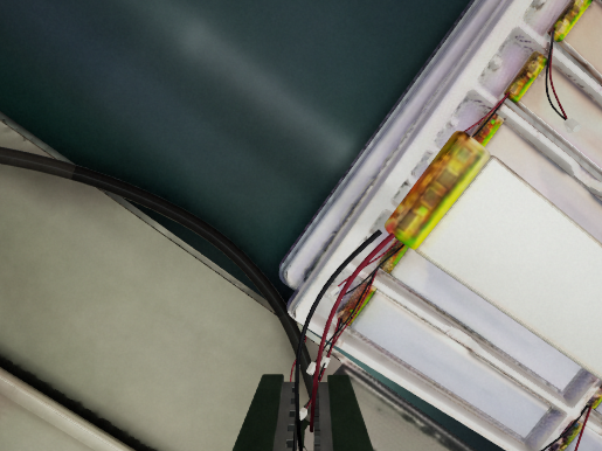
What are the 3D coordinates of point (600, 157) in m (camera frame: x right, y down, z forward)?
(0.146, -0.033, 0.186)

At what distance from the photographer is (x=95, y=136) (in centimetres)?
19.3

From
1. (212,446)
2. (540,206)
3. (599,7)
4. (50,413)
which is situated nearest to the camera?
(540,206)

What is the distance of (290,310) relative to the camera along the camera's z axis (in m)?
0.196

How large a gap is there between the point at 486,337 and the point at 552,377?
0.148 ft

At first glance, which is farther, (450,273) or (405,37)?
(405,37)

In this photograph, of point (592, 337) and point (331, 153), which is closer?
point (592, 337)

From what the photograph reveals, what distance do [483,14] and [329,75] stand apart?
76 millimetres

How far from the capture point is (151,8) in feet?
0.602

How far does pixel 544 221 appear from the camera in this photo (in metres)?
0.077

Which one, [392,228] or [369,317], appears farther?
[369,317]

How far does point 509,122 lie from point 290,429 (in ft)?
0.567

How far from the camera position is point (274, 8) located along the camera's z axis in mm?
185

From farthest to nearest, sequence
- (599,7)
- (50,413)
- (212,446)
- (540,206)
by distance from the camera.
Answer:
(212,446) → (50,413) → (599,7) → (540,206)

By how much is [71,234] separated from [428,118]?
0.596ft

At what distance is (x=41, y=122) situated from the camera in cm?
19.1

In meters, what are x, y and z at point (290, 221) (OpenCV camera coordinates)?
(-0.005, -0.002, 0.203)

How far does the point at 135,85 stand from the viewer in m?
0.189

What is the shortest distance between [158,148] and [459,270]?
0.161 meters

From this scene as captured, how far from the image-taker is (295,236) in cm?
20.4

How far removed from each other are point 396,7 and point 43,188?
193 mm

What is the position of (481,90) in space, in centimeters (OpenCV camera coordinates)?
(8.3, -6.2, 17.6)

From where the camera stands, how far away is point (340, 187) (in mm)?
193
